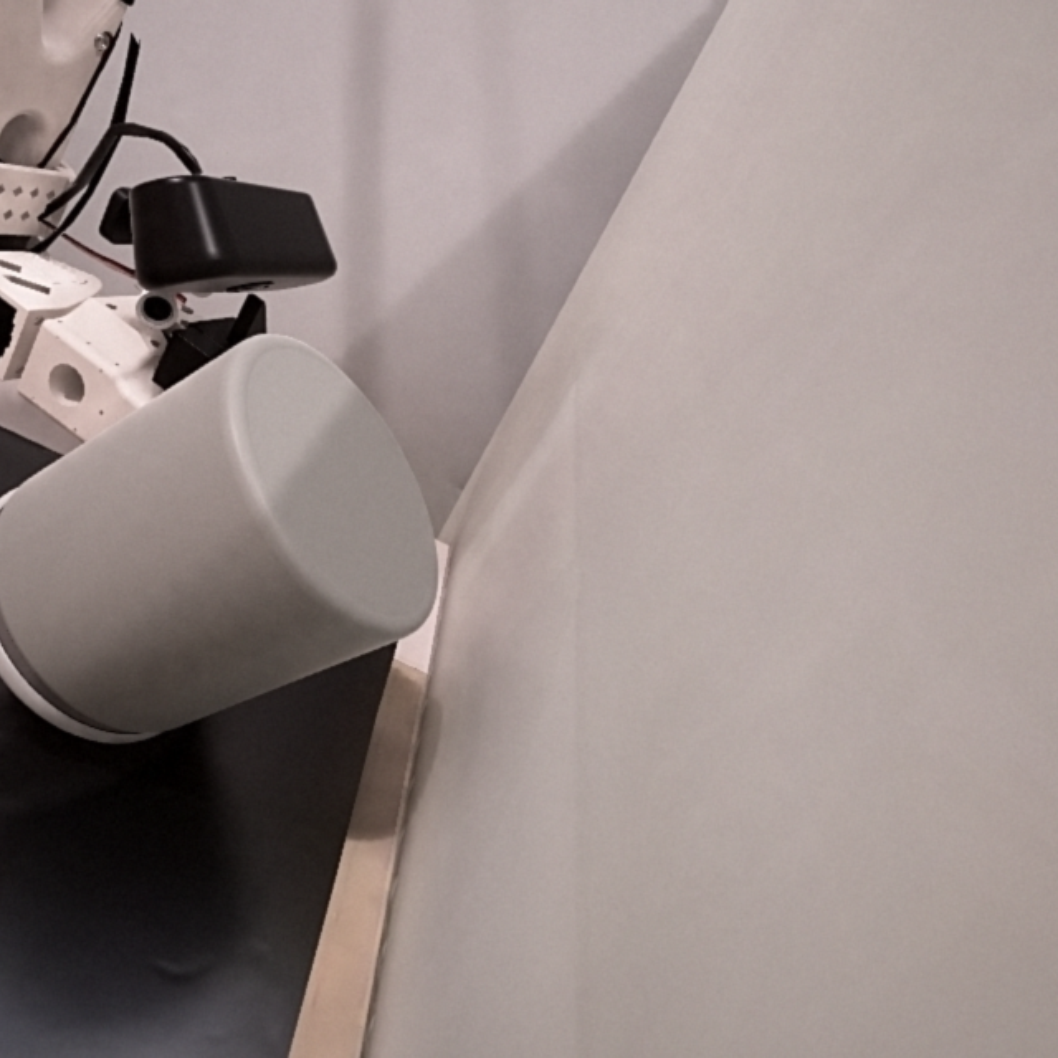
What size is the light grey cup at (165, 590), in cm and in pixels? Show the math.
True size ≈ 12.7 cm
Opposite edges: (11, 690), (396, 442)
Size in the image = √((396 − 11)² + (690 − 442)²) = 458 px
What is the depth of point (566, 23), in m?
0.460
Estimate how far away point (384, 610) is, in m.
0.230
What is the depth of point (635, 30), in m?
0.460
